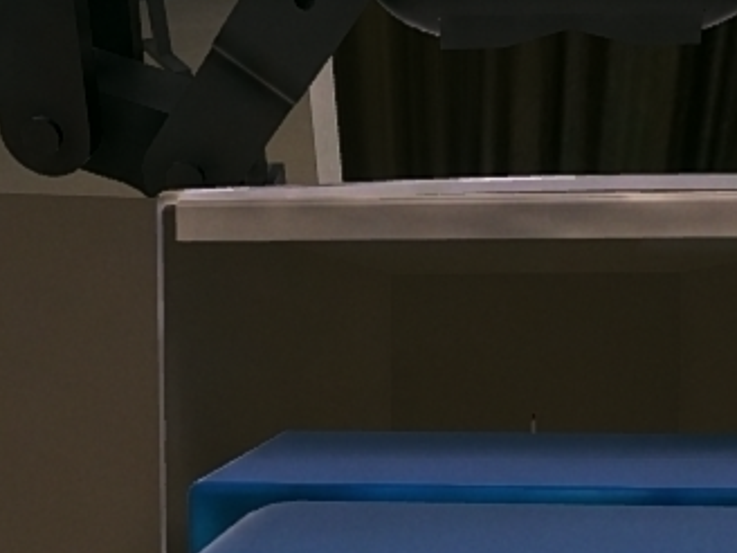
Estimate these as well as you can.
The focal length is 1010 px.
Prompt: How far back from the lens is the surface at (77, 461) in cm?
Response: 9.5

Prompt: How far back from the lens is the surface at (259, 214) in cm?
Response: 9.6

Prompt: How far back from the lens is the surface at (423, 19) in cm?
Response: 12.4

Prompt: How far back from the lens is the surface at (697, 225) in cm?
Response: 9.1

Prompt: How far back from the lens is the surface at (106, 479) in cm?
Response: 9.5

